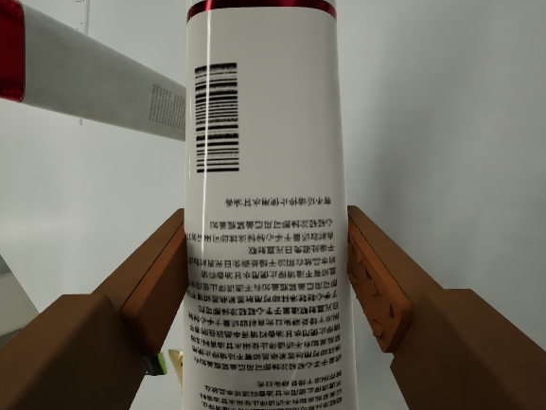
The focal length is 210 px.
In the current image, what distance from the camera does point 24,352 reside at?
22mm

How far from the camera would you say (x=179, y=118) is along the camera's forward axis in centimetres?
14.1

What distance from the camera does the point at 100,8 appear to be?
0.251 meters

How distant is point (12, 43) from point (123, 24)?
0.731 feet

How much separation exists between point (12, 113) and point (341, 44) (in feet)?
2.167

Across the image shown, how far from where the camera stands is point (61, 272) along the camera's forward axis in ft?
1.219

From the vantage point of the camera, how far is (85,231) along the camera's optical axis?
0.315m

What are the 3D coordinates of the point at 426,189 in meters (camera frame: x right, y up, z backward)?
(0.086, 0.008, -0.118)

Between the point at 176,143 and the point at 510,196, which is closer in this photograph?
the point at 510,196

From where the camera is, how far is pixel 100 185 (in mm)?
282

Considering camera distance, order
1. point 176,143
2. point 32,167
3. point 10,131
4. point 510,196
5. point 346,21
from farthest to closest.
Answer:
1. point 10,131
2. point 32,167
3. point 176,143
4. point 346,21
5. point 510,196

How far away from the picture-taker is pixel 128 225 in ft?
0.849

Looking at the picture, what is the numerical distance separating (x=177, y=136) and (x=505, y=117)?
0.185m

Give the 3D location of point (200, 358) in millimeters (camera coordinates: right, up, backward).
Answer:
(-19, -40, -52)

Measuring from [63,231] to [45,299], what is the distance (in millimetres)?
206

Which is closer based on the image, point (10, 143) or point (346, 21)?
point (346, 21)

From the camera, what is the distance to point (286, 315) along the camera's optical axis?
0.049m
